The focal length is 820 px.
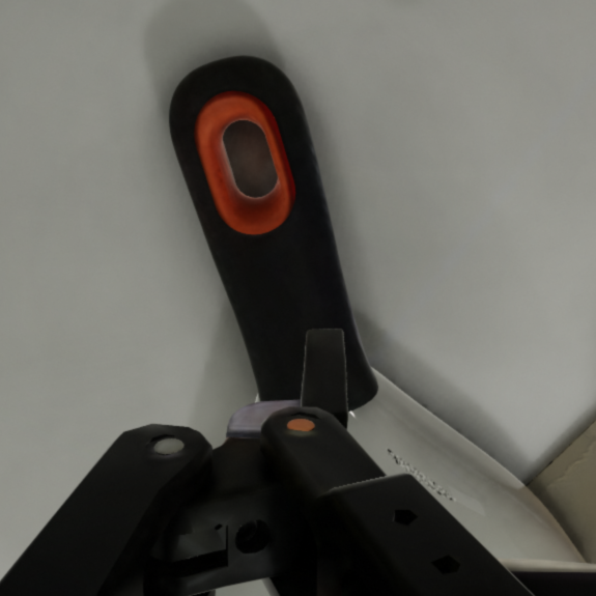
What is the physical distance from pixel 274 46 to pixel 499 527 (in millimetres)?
158

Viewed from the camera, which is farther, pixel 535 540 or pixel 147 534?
pixel 535 540

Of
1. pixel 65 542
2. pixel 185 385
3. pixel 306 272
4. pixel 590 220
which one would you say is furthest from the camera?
pixel 185 385

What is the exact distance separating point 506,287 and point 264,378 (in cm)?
8.3

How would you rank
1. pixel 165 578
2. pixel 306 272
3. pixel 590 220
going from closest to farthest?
pixel 165 578
pixel 306 272
pixel 590 220

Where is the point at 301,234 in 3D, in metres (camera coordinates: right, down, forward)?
(0.001, -0.017, 0.222)

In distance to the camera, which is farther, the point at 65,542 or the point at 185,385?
the point at 185,385

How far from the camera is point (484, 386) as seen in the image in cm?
26.9

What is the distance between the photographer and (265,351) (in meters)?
0.232

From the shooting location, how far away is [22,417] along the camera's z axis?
0.278 metres

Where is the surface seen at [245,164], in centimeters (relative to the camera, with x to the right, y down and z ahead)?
(-1.6, -4.0, 24.8)

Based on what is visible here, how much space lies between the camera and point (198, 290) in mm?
261

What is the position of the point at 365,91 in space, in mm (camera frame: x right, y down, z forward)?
(20, -61, 239)

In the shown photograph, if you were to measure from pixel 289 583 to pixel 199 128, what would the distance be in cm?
13.1

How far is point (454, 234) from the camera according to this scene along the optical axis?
0.252 m

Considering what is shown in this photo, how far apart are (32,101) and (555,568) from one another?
20.5cm

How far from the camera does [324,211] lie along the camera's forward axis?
226 millimetres

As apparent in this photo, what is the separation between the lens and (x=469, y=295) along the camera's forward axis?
10.18 inches

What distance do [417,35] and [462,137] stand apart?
0.107 feet

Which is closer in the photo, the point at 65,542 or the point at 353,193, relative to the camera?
the point at 65,542

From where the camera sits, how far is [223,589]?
26.0 cm

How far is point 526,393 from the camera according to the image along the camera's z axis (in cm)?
26.9

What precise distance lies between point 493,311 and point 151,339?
0.110 m
